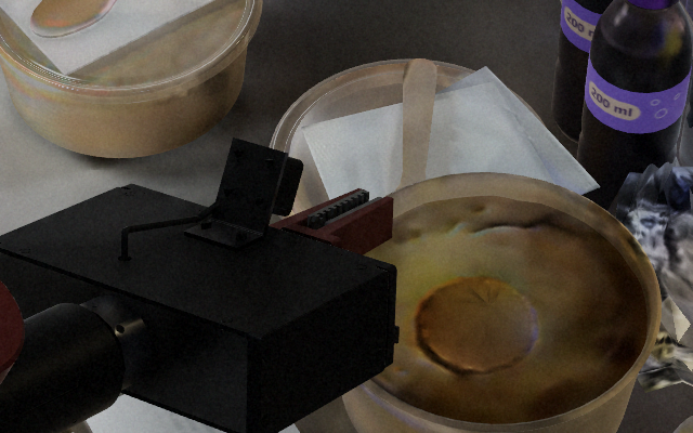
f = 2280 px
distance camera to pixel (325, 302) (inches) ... 34
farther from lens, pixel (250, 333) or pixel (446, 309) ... pixel (446, 309)
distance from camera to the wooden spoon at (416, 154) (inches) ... 44
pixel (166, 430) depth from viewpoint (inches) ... 42
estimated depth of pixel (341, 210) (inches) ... 39
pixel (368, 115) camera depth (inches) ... 45
